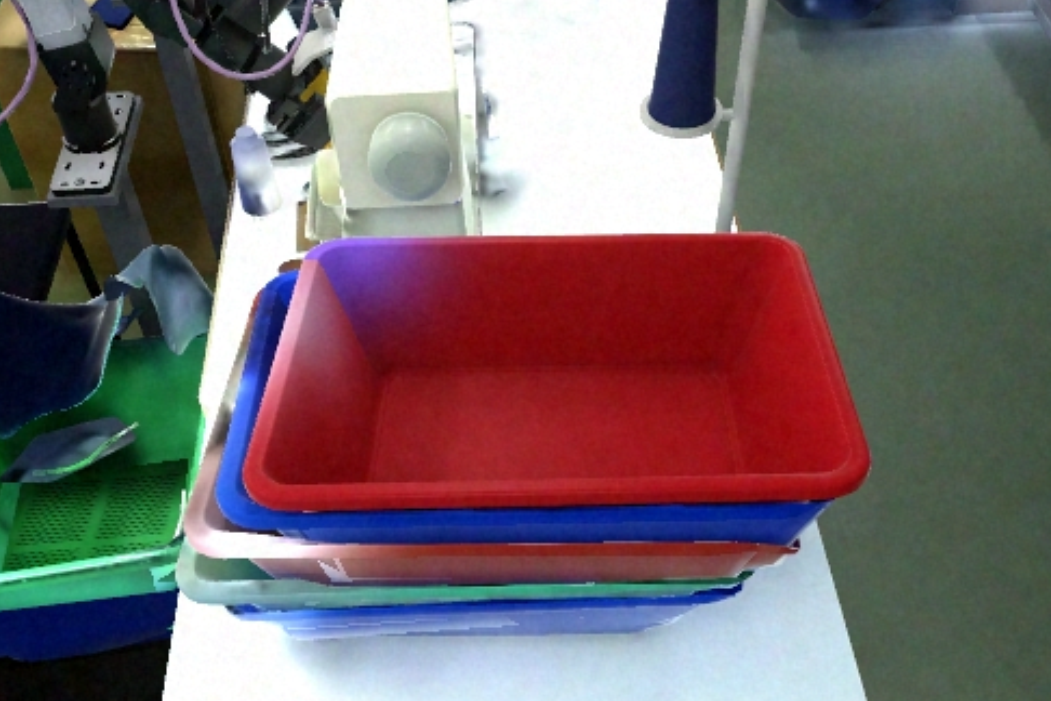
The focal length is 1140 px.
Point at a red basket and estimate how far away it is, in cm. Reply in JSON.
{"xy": [450, 422], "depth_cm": 94.6}
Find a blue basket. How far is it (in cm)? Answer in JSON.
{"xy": [636, 522], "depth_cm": 77.1}
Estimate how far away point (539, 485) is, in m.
0.726
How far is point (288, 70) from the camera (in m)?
1.329
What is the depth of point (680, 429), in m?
0.932
